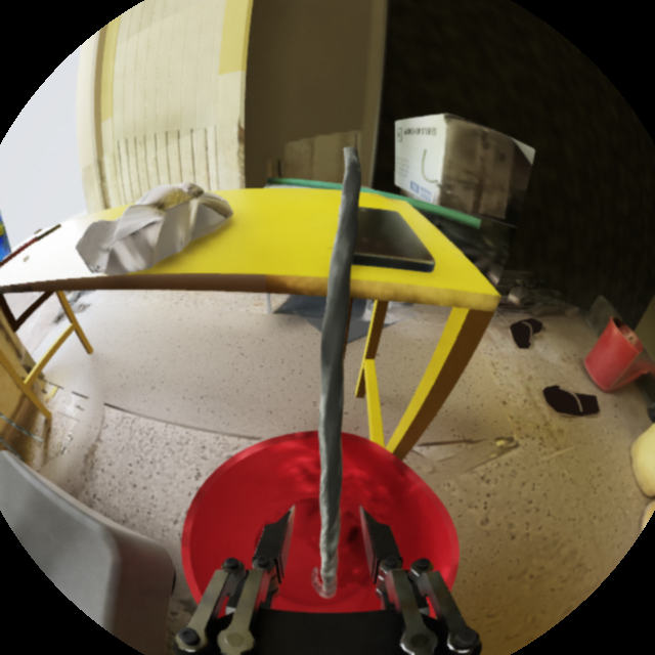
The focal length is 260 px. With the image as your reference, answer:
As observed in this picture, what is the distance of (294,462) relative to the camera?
356mm

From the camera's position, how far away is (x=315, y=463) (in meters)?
0.37

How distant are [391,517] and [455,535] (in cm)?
15.2

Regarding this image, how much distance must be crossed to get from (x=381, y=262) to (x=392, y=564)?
0.567 ft

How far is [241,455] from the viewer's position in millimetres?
294

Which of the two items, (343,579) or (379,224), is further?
(343,579)

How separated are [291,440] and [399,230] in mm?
283

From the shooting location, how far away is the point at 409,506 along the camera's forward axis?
0.29 m

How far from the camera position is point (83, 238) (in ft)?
0.41

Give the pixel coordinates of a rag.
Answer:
(144,235)

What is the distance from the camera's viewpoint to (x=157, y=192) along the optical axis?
0.14 meters

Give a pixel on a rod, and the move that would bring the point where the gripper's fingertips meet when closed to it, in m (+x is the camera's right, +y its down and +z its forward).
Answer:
[348,222], offset (0.013, -0.182, 0.015)

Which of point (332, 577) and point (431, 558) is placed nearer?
point (332, 577)

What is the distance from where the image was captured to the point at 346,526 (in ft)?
1.45

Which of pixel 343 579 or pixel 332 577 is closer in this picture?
pixel 332 577

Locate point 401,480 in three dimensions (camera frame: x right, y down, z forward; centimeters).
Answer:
(10.1, 20.8, 30.0)

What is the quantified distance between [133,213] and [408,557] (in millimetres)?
520

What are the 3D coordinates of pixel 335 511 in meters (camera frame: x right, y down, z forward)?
(0.005, 0.117, 0.135)

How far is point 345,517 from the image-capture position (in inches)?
18.01
